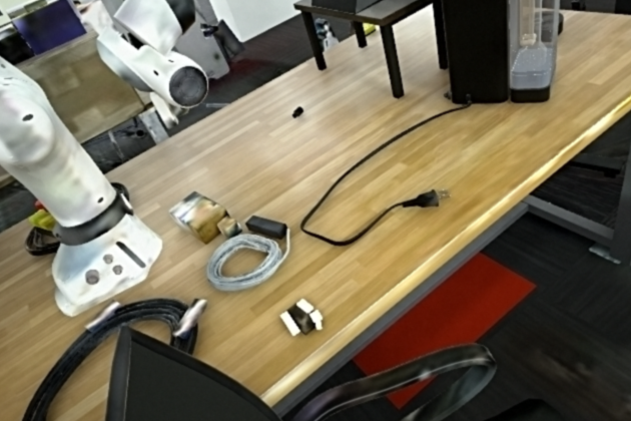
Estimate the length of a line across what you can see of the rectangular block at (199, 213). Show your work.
Actual span ~ 7.9 cm
Edge pixels: (187, 232), (209, 199)
Apparent span = sqrt((209 - 187)**2 + (232 - 199)**2) = 40 px
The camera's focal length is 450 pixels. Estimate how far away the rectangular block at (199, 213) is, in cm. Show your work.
Depth = focal length * actual span / apparent span = 450 * 7.9 / 40 = 88.9 cm
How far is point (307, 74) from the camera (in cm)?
136.1
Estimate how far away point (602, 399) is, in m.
1.165
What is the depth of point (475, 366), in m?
0.724
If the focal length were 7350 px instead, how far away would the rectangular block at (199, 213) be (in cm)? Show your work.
Depth = focal length * actual span / apparent span = 7350 * 7.9 / 40 = 1451.6 cm
